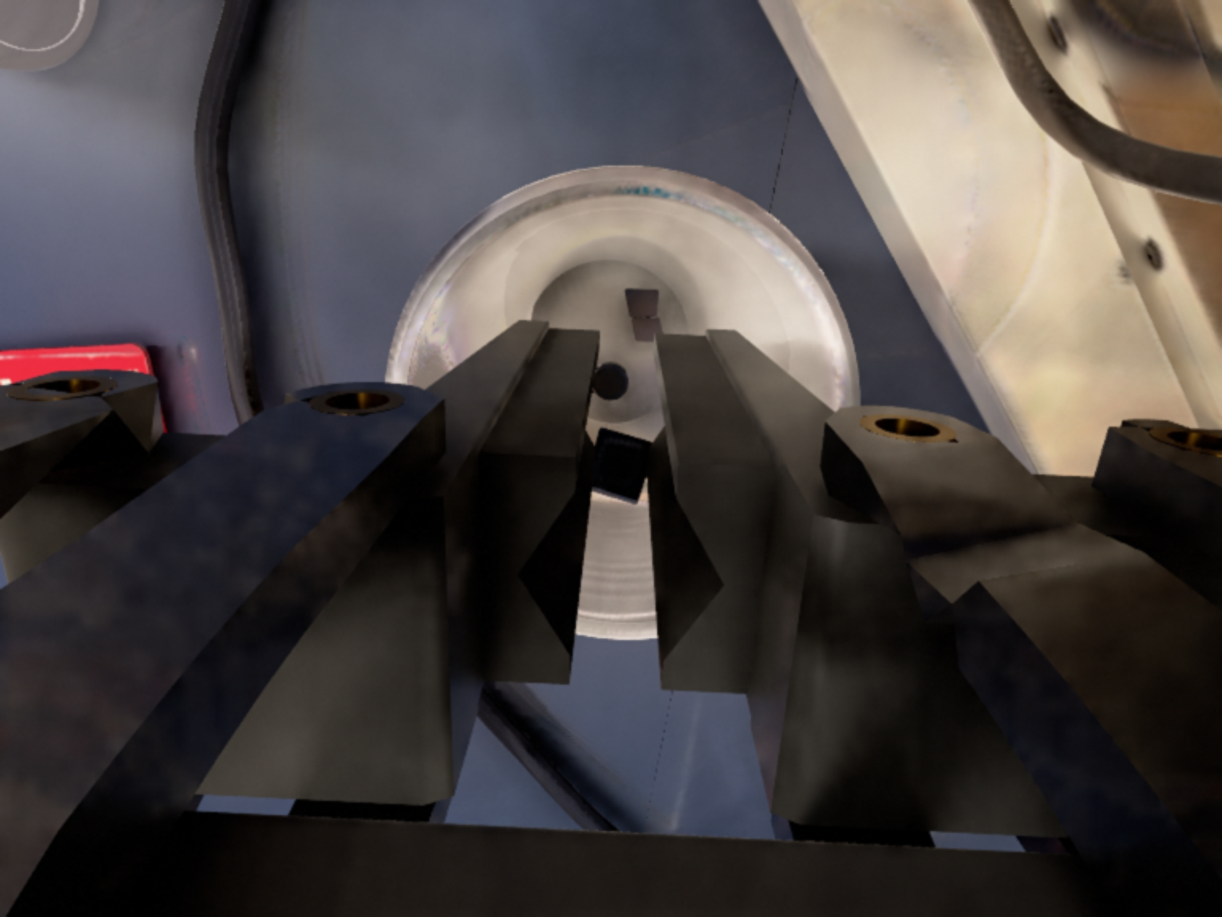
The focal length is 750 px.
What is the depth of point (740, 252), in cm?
12.1
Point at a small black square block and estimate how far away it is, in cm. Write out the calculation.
Location: (614, 449)
Opposite edges: (610, 496), (628, 434)
Size in the image = sqrt((628 - 610)^2 + (496 - 434)^2) = 65 px
Physical size: about 1.0 cm
Distance = focal length * physical size / size in the image = 750 * 1.0 / 65 = 11.5 cm
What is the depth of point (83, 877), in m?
0.018
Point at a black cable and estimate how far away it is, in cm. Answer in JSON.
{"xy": [233, 26], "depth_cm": 17.0}
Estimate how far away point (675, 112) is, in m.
0.183
